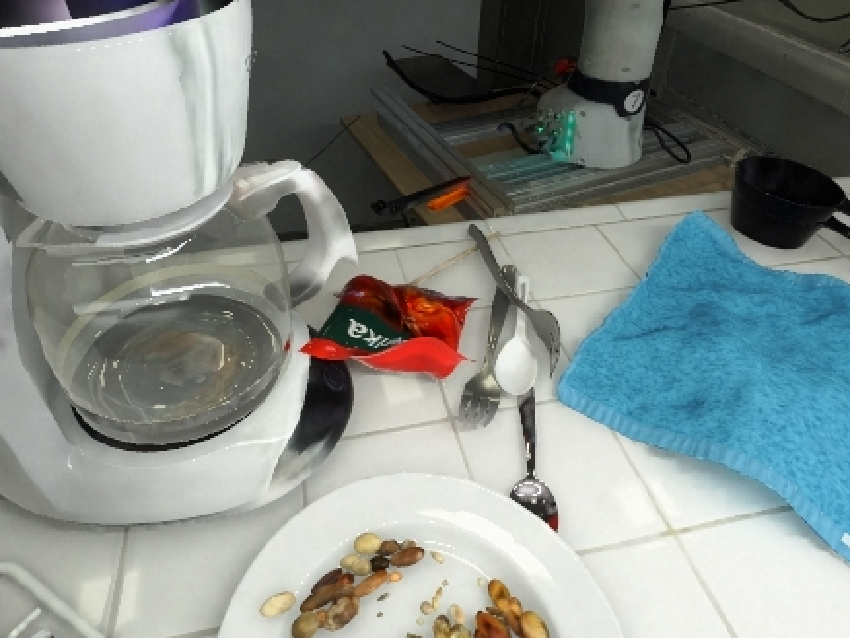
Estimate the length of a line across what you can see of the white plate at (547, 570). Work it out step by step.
True size ≈ 20.5 cm
Edge pixels: (217, 633), (621, 633)
Size in the image = 621 − 217 = 404 px
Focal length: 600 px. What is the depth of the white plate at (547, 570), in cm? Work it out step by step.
Distance from the camera = focal length × true size ÷ size in the image = 600 × 20.5 ÷ 404 = 30.4 cm
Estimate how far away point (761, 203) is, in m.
0.59
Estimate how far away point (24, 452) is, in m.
0.33
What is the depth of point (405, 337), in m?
0.47
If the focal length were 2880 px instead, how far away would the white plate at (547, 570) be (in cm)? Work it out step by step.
Distance from the camera = focal length × true size ÷ size in the image = 2880 × 20.5 ÷ 404 = 146.1 cm
